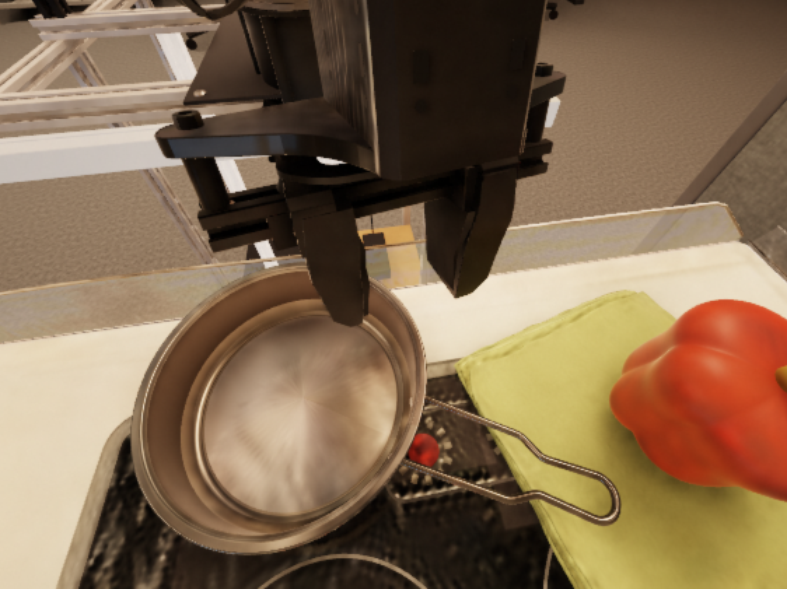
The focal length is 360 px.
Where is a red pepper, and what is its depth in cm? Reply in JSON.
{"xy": [713, 423], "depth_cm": 8.9}
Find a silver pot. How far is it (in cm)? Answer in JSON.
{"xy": [329, 407], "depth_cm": 14.2}
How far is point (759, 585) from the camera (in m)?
0.10
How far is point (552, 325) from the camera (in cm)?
16.4
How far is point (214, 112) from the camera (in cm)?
27.7
